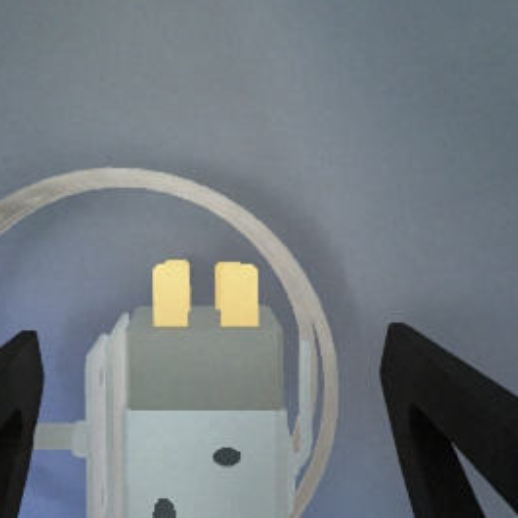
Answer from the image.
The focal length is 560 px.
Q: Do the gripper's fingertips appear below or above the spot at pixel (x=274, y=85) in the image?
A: below
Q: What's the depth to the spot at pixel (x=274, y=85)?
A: 12.3 cm
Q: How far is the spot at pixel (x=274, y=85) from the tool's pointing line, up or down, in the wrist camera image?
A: up: 4.5 cm
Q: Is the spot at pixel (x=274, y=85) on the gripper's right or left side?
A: right
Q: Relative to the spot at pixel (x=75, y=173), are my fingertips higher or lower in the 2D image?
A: lower
